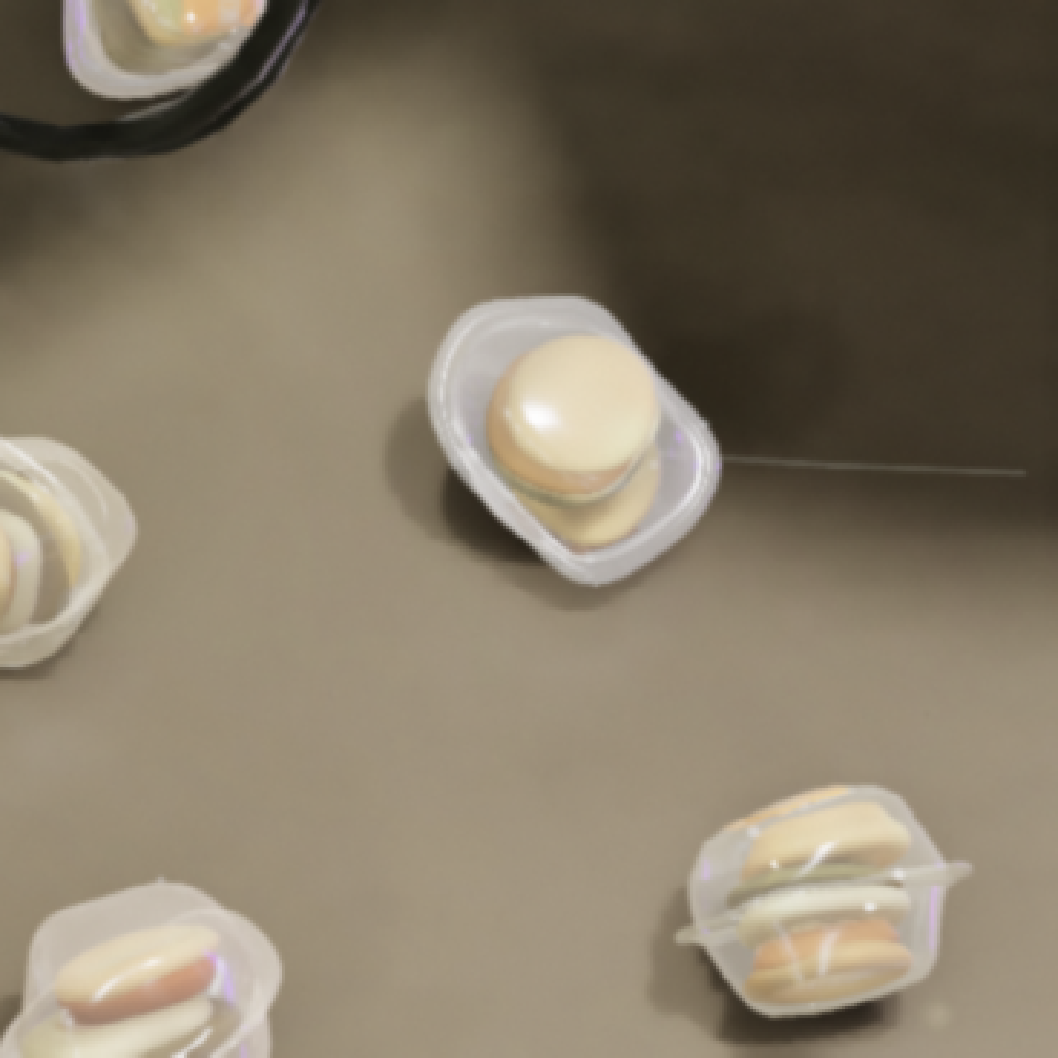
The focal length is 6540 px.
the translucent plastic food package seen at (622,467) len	4.9cm
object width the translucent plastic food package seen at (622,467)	3.3cm
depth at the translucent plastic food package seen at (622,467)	101.1cm
